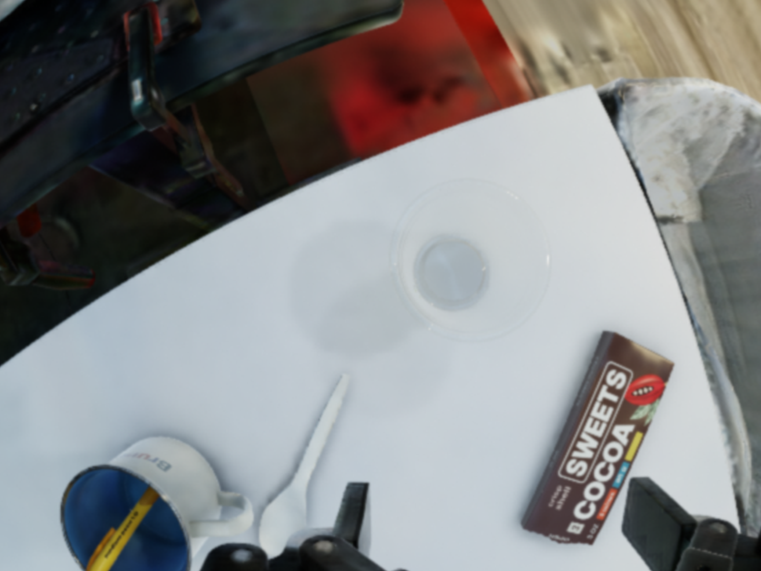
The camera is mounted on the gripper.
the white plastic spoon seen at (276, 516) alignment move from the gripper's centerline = left 0.135m / down 0.104m
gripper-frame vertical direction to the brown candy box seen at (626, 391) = down
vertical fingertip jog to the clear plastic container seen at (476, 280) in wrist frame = up 0.068m
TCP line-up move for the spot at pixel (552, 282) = right 0.075m / up 0.067m
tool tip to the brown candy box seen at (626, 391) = 0.224m
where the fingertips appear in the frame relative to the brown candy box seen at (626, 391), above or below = below
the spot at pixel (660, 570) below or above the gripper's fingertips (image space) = below
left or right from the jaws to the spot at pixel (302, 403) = left
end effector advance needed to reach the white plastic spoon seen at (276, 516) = 0.171m
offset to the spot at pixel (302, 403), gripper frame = left 0.109m / down 0.018m / forward 0.183m
